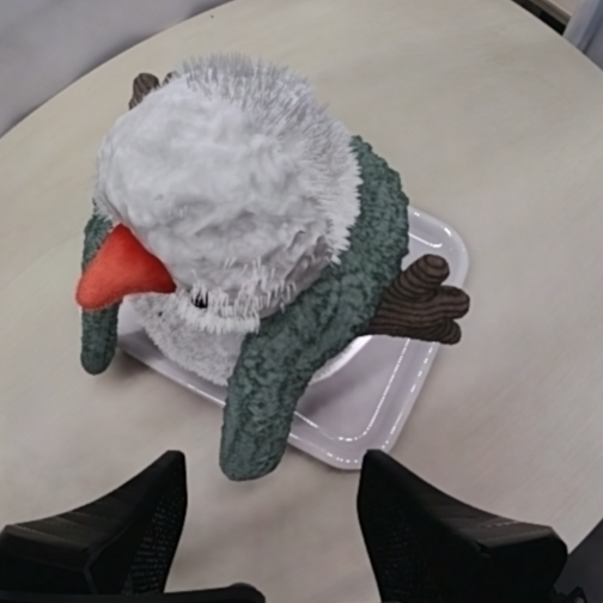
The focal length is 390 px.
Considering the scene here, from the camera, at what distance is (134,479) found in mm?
85

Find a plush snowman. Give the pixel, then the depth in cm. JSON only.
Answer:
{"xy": [254, 230], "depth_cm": 10.9}

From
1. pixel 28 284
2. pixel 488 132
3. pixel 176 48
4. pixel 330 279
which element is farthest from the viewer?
pixel 176 48

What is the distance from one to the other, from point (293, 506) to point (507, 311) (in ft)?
0.712

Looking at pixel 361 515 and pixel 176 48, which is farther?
pixel 176 48

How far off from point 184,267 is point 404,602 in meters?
0.110

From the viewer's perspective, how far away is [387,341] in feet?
0.870

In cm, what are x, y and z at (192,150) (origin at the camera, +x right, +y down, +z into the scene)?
(-2.9, -4.3, 10.1)

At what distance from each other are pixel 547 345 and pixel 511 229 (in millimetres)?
101

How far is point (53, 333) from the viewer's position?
0.279m

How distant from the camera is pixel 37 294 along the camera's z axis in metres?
0.292

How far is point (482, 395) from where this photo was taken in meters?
0.258

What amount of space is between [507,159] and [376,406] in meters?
0.269

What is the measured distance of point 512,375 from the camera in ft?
0.859

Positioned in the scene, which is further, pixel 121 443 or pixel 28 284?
pixel 28 284

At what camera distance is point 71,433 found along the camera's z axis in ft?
0.827

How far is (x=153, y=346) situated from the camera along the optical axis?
26.5cm

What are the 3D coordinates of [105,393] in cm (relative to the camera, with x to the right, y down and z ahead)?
(-14.8, 6.7, 26.2)
